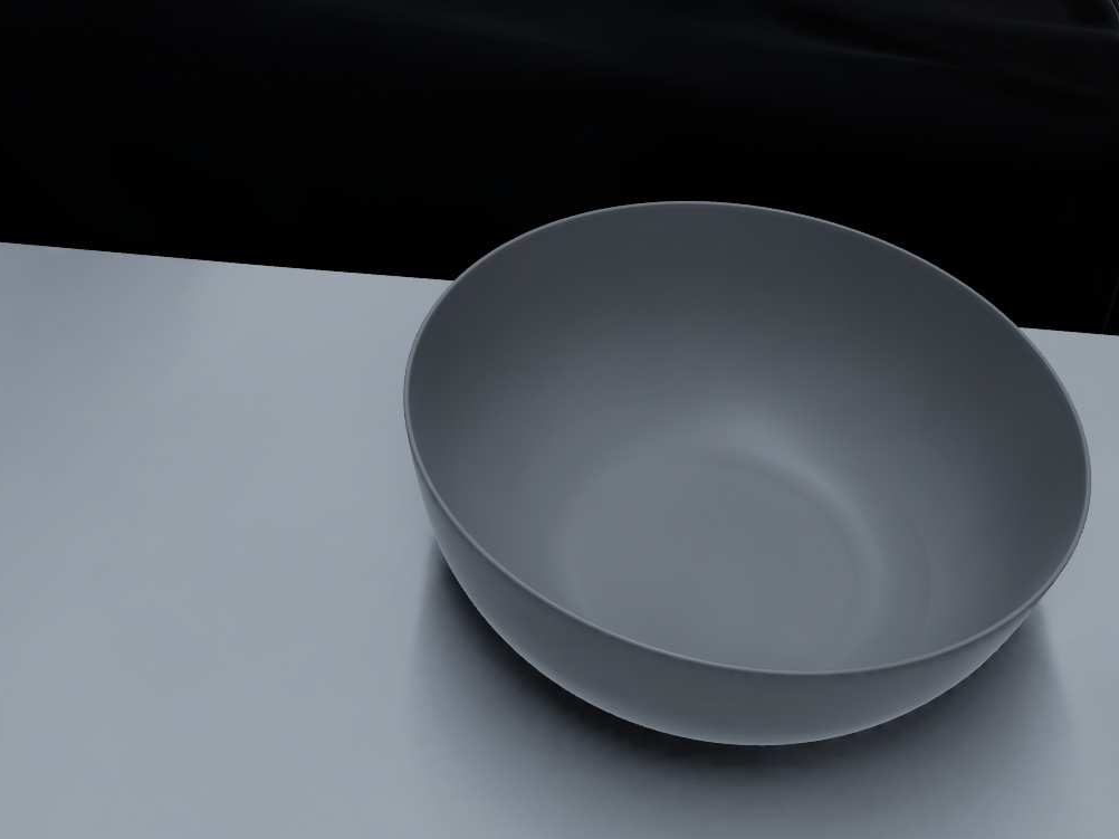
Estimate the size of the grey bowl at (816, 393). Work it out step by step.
Actual size ≈ 17.2 cm
Edges: (415, 473), (1090, 473)
Apparent size = 1090 − 415 = 675 px
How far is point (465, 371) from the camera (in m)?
0.382
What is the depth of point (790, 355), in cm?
42.5
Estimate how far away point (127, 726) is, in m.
0.342
